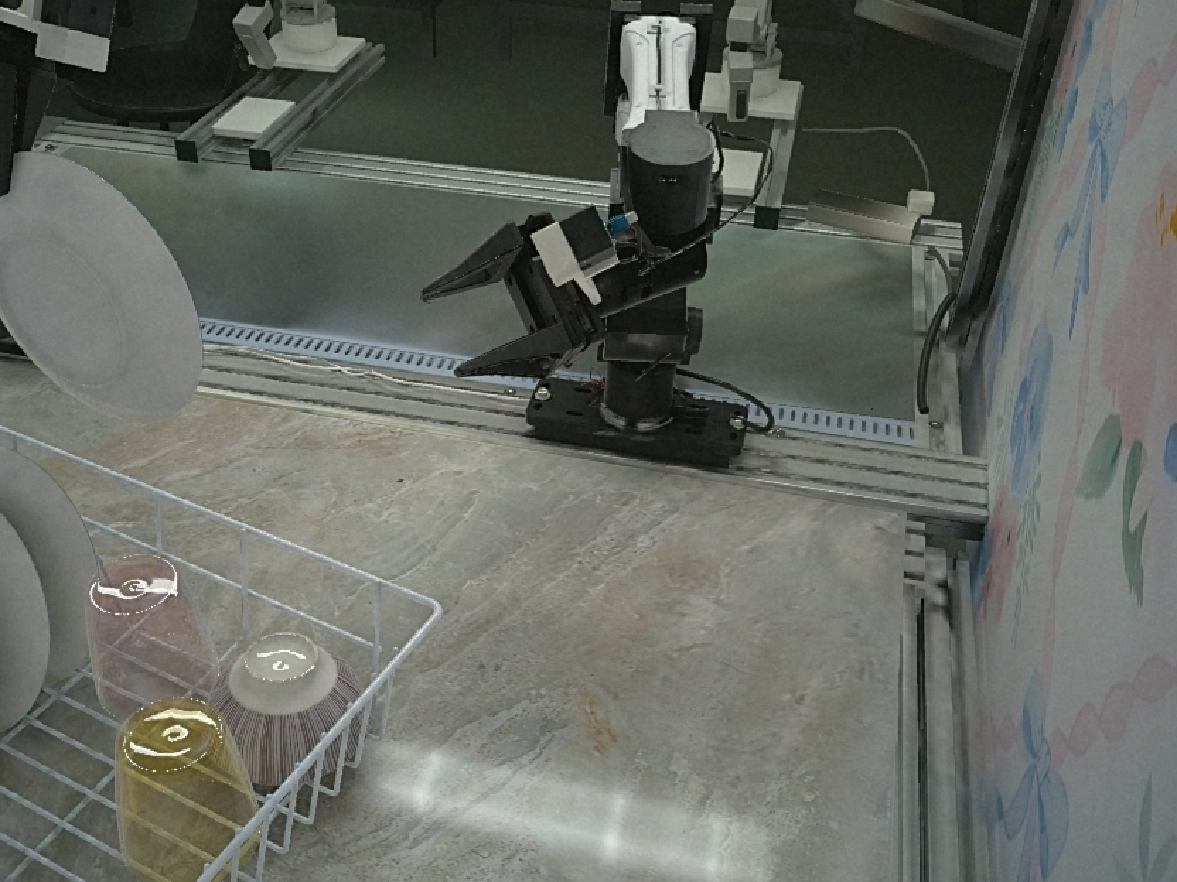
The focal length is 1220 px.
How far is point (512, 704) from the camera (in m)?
0.870
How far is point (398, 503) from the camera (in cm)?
105.1
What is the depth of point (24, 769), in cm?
81.7
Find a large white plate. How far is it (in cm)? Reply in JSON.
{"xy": [68, 280], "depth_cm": 77.9}
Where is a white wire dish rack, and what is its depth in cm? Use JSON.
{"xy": [211, 869], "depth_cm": 61.9}
